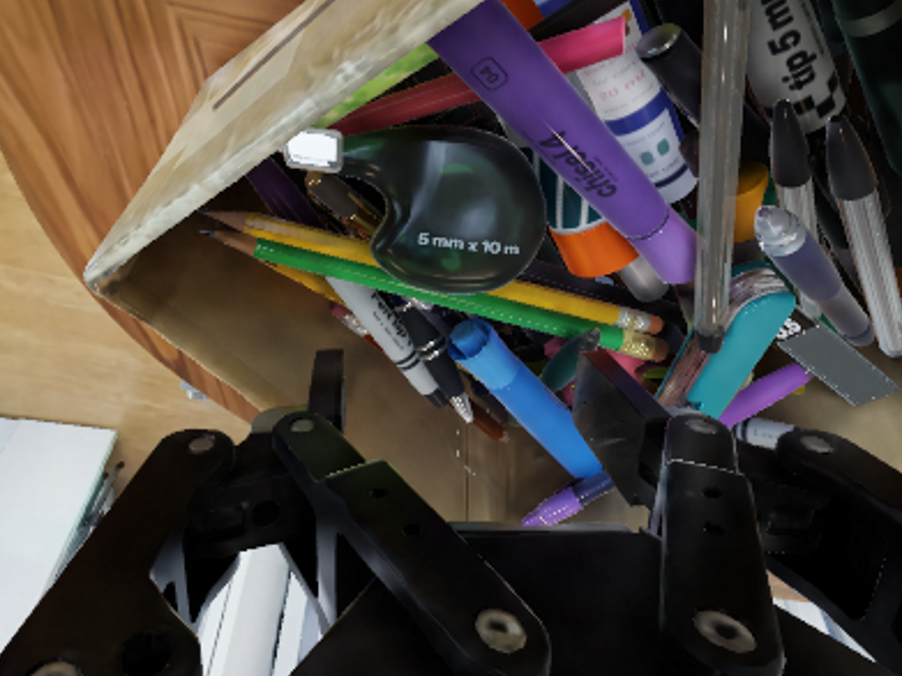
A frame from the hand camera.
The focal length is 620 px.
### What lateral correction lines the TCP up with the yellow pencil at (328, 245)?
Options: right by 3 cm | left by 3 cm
left by 3 cm

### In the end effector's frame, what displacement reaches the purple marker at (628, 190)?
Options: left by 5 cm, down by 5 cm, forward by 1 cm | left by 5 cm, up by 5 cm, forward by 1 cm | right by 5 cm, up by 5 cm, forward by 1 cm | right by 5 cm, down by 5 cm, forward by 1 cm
right by 5 cm, up by 5 cm, forward by 1 cm

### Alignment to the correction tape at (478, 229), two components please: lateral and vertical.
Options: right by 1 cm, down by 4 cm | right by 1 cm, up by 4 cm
right by 1 cm, up by 4 cm

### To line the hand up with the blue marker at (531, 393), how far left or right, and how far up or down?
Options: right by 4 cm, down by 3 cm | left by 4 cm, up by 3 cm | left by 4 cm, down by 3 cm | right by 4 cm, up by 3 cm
right by 4 cm, down by 3 cm

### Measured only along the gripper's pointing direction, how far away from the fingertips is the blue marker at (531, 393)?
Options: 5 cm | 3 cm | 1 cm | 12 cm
5 cm

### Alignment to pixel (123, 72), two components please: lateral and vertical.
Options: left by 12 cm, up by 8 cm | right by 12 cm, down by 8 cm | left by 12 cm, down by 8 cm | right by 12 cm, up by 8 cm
left by 12 cm, up by 8 cm

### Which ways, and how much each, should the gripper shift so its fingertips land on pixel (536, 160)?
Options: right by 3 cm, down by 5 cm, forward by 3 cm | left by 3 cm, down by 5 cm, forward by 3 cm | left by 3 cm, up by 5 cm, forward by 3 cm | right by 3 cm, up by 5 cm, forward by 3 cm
right by 3 cm, up by 5 cm, forward by 3 cm

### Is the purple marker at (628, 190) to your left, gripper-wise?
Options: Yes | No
No

